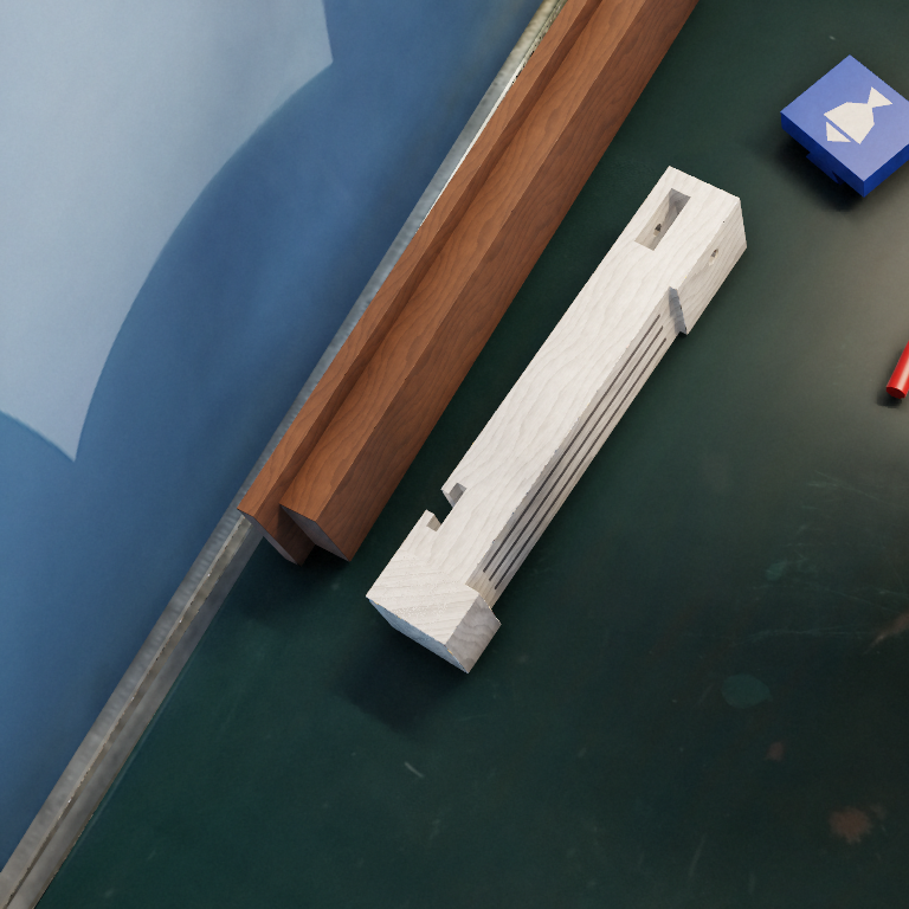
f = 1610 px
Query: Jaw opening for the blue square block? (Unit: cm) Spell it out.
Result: five centimetres
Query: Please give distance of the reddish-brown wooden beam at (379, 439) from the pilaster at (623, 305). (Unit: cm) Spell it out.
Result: twelve centimetres
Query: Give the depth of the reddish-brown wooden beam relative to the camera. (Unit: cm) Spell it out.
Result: seventy centimetres
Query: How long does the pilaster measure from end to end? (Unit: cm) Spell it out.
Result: twenty-four centimetres
